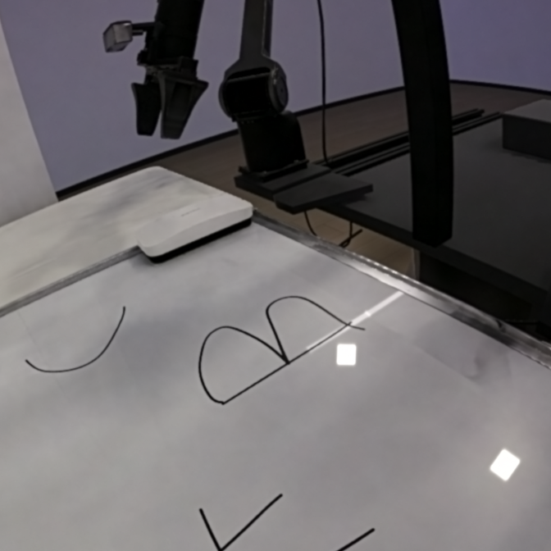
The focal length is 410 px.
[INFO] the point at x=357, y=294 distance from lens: 321 mm.
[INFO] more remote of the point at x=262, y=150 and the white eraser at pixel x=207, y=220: The point at x=262, y=150.
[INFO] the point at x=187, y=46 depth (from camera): 433 mm.
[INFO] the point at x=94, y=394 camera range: 261 mm.
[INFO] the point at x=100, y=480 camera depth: 200 mm.
